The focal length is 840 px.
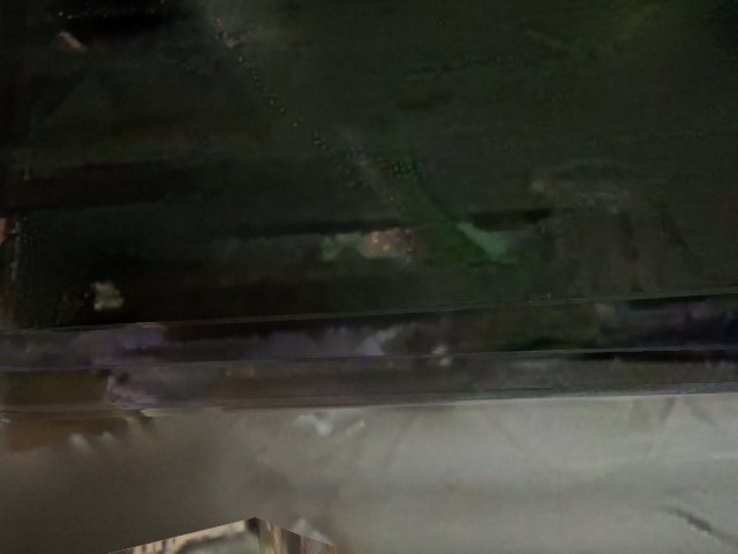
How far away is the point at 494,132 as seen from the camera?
276mm

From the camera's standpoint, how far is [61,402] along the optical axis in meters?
0.273

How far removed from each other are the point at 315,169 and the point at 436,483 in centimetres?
11.6

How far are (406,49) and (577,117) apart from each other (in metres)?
0.063

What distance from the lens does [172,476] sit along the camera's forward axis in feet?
0.999

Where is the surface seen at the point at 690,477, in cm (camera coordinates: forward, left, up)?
(28.3, -10.8, -6.7)

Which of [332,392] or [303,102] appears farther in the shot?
[303,102]

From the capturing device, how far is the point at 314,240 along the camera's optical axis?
0.892 ft

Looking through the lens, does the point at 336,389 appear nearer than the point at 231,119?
Yes

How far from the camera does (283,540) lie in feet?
0.698

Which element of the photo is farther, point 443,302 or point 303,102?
point 303,102

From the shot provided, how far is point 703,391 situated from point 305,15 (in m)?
0.183

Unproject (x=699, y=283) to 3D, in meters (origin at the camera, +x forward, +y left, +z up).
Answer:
(0.253, -0.099, -0.002)

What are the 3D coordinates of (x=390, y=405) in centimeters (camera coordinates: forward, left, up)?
(30.0, -0.8, -4.6)

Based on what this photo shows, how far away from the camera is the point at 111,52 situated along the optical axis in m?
0.303

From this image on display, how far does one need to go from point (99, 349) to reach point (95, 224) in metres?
0.042

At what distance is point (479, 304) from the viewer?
26.0 centimetres

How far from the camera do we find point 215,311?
268mm

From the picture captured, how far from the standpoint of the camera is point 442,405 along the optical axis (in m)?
0.301

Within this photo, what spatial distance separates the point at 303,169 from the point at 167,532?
0.449ft

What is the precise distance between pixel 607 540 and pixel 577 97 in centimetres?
14.7
